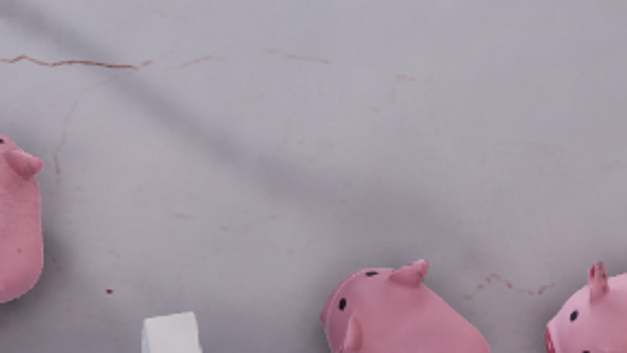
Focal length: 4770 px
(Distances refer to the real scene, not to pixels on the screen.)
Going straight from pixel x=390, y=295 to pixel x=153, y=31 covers 0.4 ft.
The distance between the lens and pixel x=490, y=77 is 4.3 ft.
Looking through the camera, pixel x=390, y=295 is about 4.1 ft away.
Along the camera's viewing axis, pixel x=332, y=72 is 4.3 ft out.
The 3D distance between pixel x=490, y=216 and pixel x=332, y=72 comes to 0.2 ft.
